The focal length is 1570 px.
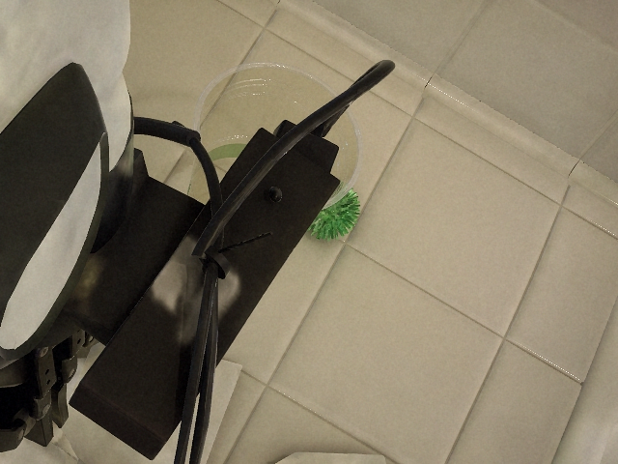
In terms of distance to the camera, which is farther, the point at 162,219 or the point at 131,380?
the point at 162,219

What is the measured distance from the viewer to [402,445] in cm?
89.8

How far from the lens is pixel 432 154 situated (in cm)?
100.3

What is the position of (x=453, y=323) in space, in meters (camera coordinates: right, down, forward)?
(0.087, 0.055, 0.948)

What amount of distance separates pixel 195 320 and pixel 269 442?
1.057ft

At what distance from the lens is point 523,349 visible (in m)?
0.96

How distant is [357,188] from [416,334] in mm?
102

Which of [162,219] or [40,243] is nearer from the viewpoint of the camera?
[40,243]

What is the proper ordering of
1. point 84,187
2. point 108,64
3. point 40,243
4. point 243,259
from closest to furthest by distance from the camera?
point 40,243 → point 84,187 → point 108,64 → point 243,259

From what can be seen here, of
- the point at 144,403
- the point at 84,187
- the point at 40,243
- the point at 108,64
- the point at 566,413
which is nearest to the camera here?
the point at 40,243

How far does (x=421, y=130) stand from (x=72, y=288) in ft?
1.82

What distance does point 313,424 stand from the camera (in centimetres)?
88.6

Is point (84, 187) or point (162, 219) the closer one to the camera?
point (84, 187)

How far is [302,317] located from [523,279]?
0.15 meters

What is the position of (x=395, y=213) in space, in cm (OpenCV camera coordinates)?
(5.4, -1.2, 97.3)

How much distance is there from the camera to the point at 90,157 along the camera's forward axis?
0.45m

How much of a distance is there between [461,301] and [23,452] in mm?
313

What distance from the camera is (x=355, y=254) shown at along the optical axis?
0.95 m

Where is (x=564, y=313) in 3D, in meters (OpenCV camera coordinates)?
(0.159, 0.051, 0.977)

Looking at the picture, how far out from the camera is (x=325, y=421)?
891 millimetres

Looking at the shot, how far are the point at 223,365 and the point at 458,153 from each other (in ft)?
0.76

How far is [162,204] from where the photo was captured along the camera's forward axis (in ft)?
1.92

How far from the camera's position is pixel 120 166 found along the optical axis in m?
0.55
